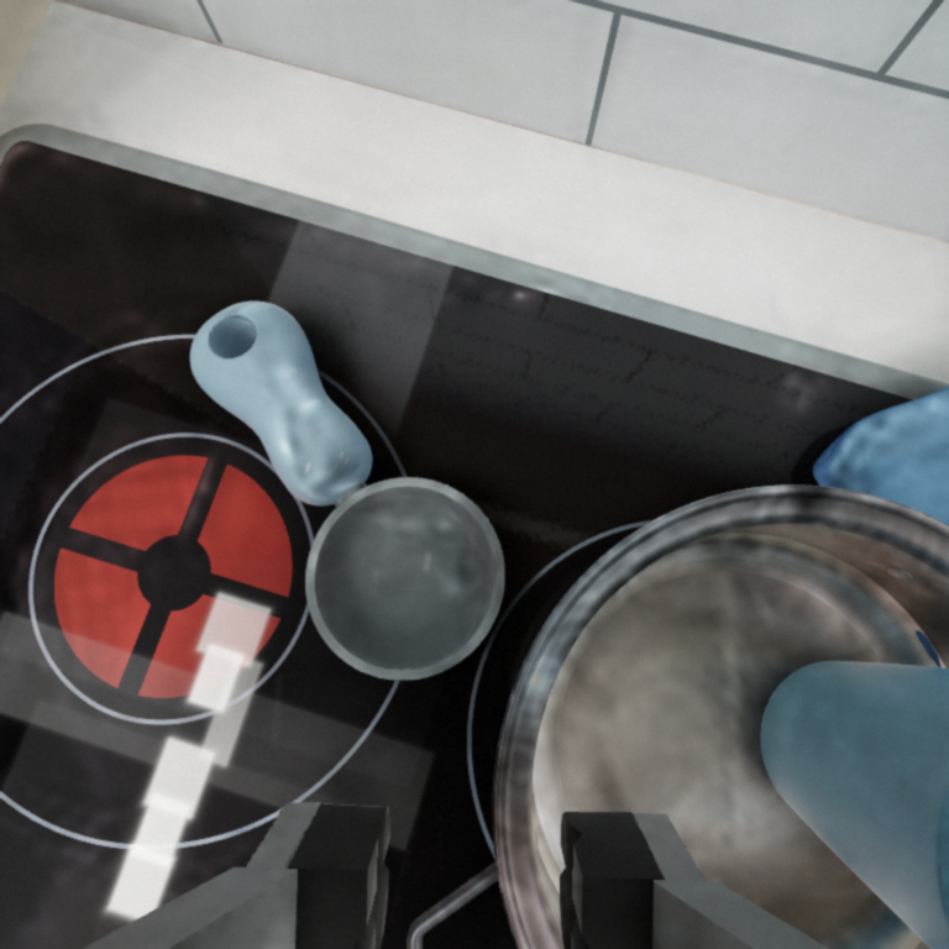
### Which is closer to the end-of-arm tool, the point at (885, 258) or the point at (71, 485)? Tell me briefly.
The point at (71, 485) is the nearer one.

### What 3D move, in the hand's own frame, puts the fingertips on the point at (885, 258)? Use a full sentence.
You'd move 3.9 inches to the right, 4.3 inches up and 2.0 inches forward.

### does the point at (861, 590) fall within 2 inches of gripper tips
nope

